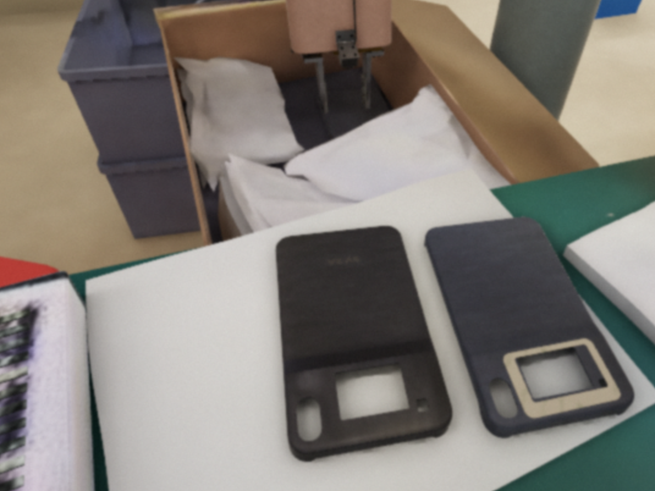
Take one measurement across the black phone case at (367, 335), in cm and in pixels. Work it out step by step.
Actual size ≈ 12.1 cm
Opposite edges: (282, 352), (427, 324)
Size in pixels = sqrt((427 - 282)^2 + (352 - 324)^2) = 148 px
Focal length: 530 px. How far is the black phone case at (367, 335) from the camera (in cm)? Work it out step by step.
Depth = focal length * actual size / size in pixels = 530 * 12.1 / 148 = 43.3 cm
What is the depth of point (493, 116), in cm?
76.9
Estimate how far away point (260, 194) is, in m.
0.644
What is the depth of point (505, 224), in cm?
53.9
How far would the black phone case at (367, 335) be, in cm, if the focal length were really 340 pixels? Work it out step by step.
Depth = focal length * actual size / size in pixels = 340 * 12.1 / 148 = 27.8 cm
